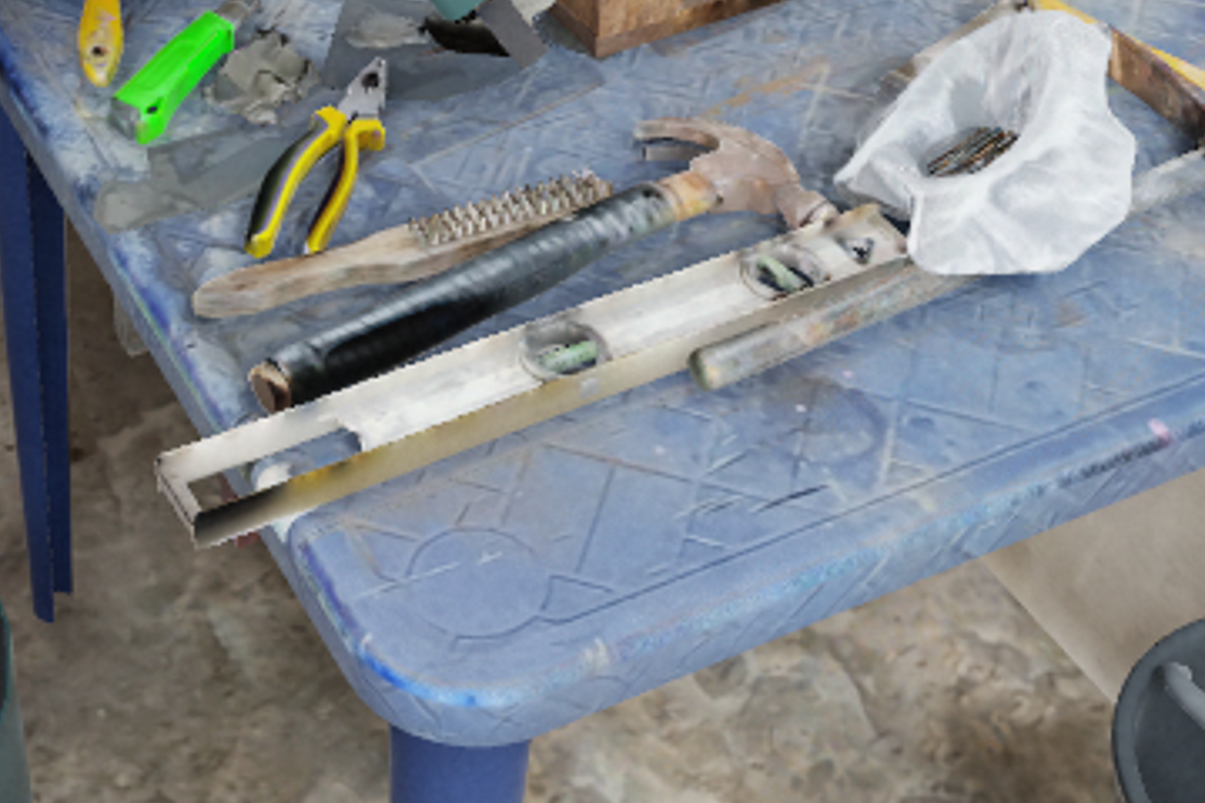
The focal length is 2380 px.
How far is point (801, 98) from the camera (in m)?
1.449
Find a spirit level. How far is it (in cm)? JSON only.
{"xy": [443, 416], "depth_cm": 120.1}
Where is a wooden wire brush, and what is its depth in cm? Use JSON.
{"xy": [353, 259], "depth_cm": 129.7}
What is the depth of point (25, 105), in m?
1.442
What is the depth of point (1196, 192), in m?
1.380
